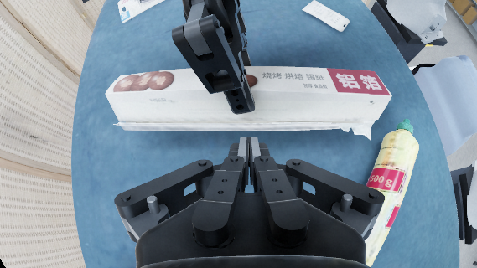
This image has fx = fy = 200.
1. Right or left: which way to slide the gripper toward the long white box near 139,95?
left
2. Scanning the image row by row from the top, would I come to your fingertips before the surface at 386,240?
Yes.
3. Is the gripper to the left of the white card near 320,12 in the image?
Yes.
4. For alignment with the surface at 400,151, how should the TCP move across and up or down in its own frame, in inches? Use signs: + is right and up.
(7.9, -1.3)
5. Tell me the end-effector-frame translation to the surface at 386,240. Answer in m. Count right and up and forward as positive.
(0.210, -0.176, 0.015)
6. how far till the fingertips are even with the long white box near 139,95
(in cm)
4.2
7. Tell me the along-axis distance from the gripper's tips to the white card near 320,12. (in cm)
27.1
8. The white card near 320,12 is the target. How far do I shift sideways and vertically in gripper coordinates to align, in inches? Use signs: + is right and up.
(6.1, 7.4)
